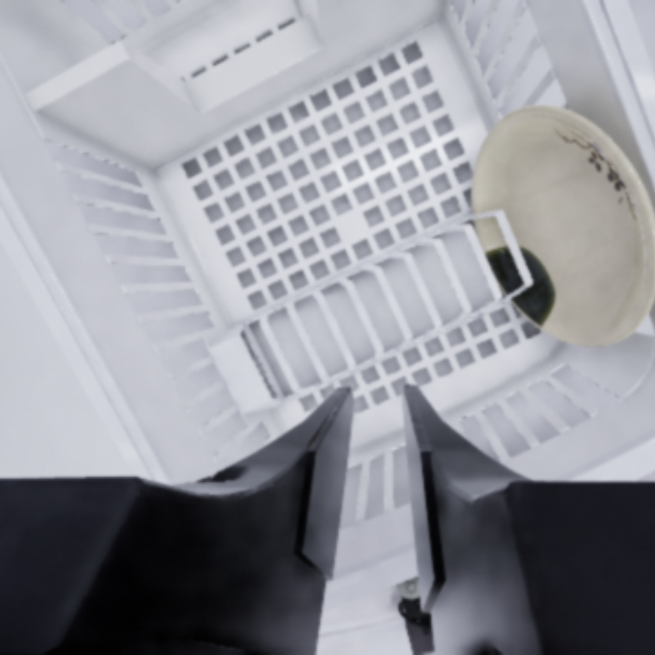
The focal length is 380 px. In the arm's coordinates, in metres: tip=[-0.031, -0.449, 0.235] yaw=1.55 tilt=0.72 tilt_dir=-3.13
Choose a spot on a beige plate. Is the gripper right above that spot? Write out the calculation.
Beige plate: at (568, 248)
Spot straight below the gripper: (389, 323)
Offset right in the image ~ 0.118 m
Offset up in the image ~ 0.056 m
Image right, in the arm's axes = (cos(yaw), sin(yaw)) = (cos(1.55), sin(1.55)) = (0.021, 1.000)
Image up, in the arm's axes = (-sin(yaw), cos(yaw)) = (-1.000, 0.021)
Move = offset right * image right + offset up * image up = 0.118 * (0.021, 1.000) + 0.056 * (-1.000, 0.021) = (-0.054, 0.119) m
Goal = tip + move = (-0.031, -0.449) + (-0.054, 0.119) = (-0.085, -0.330) m
Distance to move = sqrt((-0.054)**2 + 0.119**2) = 0.131 m
Lined up (within 0.02 m)? 0.131 >= 0.02, so no
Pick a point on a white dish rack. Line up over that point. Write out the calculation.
White dish rack: at (15, 77)
Spot straight below the gripper: (389, 323)
Offset right in the image ~ -0.215 m
Offset up in the image ~ 0.160 m
Image right, in the arm's axes = (cos(yaw), sin(yaw)) = (cos(1.55), sin(1.55)) = (0.021, 1.000)
Image up, in the arm's axes = (-sin(yaw), cos(yaw)) = (-1.000, 0.021)
Move = offset right * image right + offset up * image up = -0.215 * (0.021, 1.000) + 0.160 * (-1.000, 0.021) = (-0.165, -0.212) m
Goal = tip + move = (-0.031, -0.449) + (-0.165, -0.212) = (-0.196, -0.661) m
Distance to move = sqrt((-0.165)**2 + (-0.212)**2) = 0.269 m
Lined up before moving (within 0.02 m)? 0.269 >= 0.02, so no
